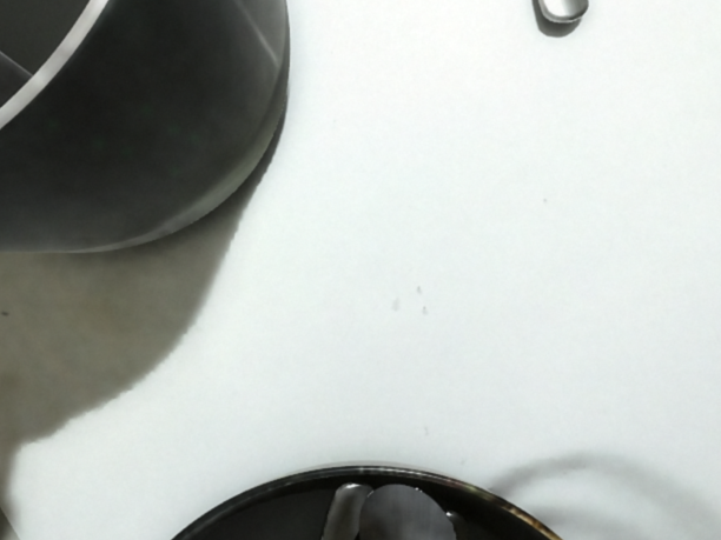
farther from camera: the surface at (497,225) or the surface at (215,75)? surface at (497,225)
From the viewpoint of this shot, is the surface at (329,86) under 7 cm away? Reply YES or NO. NO.
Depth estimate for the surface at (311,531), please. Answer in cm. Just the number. 17.9
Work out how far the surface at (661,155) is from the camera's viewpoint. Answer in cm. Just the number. 16.2
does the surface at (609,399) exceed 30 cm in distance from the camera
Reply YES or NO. NO.
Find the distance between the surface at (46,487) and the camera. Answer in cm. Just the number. 18.3
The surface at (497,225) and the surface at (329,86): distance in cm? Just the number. 9.2
